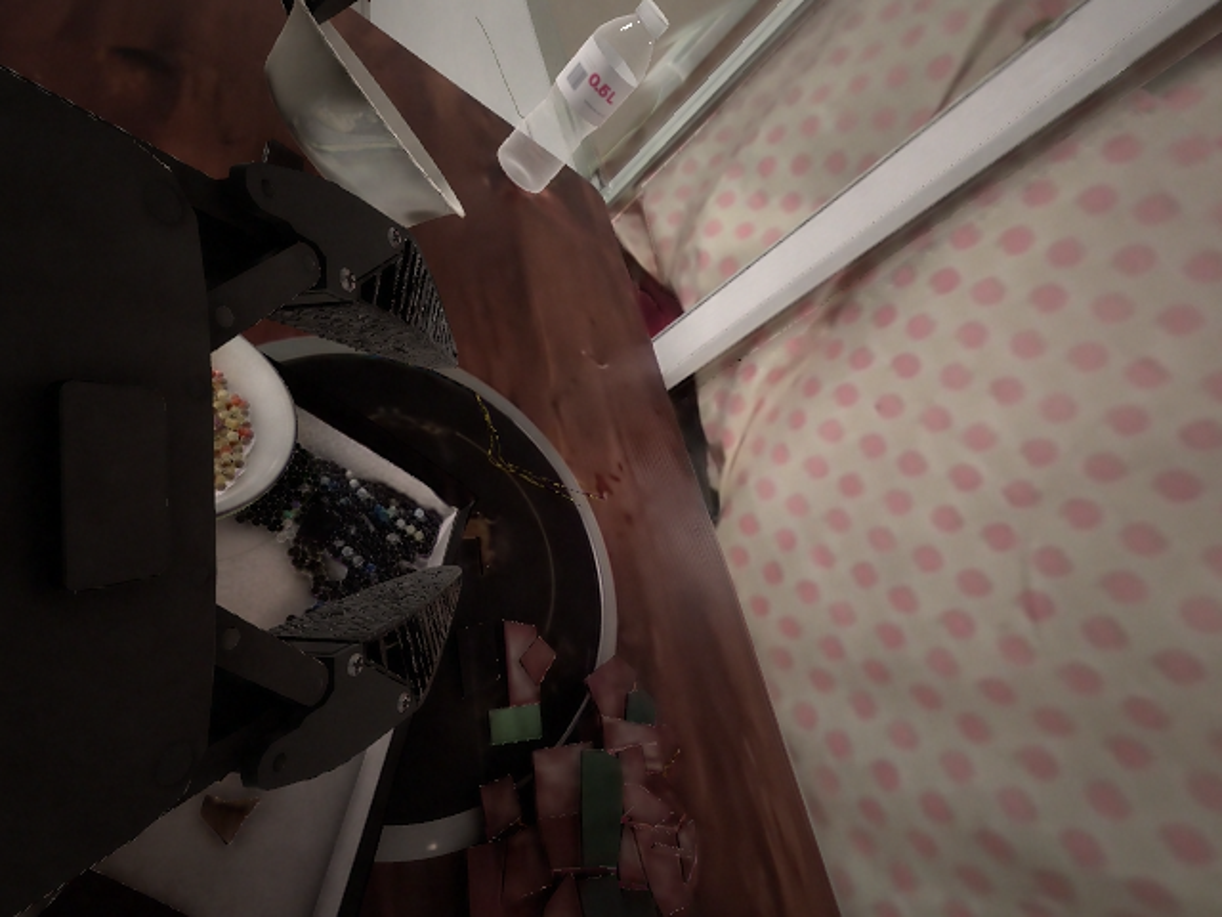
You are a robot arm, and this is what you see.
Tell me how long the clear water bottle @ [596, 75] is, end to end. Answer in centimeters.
20.5 cm
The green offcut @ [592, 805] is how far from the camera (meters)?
0.332 m
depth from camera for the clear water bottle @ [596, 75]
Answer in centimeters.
59.2 cm
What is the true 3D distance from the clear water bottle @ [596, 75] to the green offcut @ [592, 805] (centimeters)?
64.4 cm
